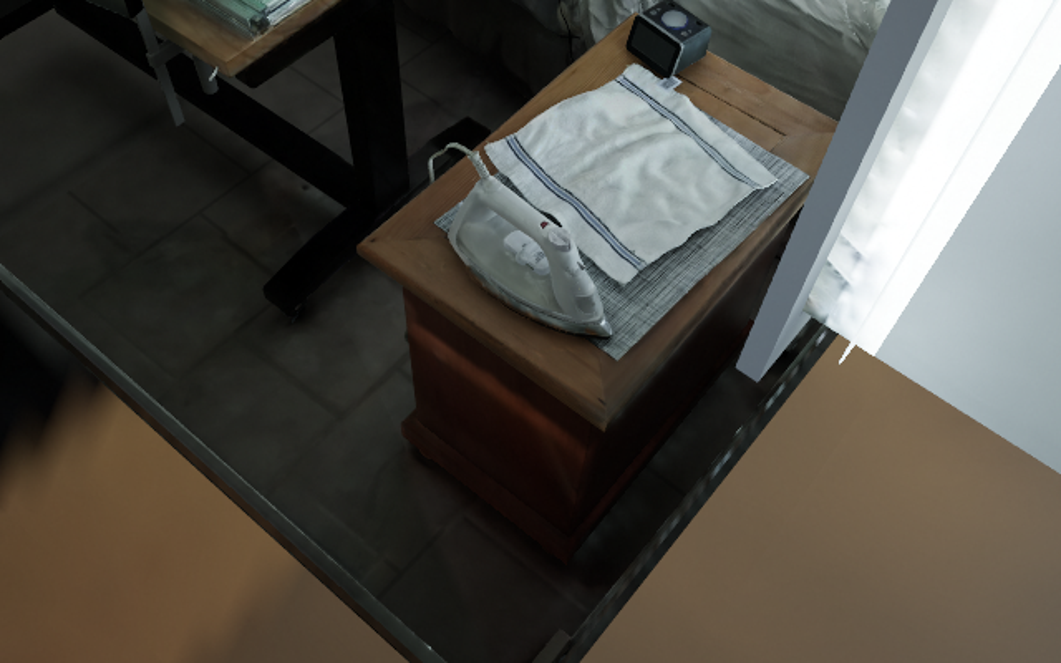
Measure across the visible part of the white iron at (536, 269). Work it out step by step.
True size ~ 25.4 cm
Opposite edges: (461, 204), (612, 336)
Apparent size = sqrt((612 - 461)**2 + (336 - 204)**2) = 201 px
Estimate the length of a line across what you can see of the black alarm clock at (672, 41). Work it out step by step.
True size ~ 11.7 cm
Opposite edges: (636, 15), (697, 59)
Apparent size = sqrt((697 - 636)**2 + (59 - 15)**2) = 75 px
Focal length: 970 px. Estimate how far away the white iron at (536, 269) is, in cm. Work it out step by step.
Distance from the camera = focal length * true size / apparent size = 970 * 25.4 / 201 = 122.6 cm
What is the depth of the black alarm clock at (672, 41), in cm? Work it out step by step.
Distance from the camera = focal length * true size / apparent size = 970 * 11.7 / 75 = 151.3 cm
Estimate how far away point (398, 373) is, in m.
1.919
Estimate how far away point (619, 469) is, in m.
1.652
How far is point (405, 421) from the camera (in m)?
1.746
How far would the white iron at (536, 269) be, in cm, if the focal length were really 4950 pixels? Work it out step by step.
Distance from the camera = focal length * true size / apparent size = 4950 * 25.4 / 201 = 625.5 cm
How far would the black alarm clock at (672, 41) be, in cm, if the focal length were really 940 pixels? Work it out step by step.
Distance from the camera = focal length * true size / apparent size = 940 * 11.7 / 75 = 146.6 cm
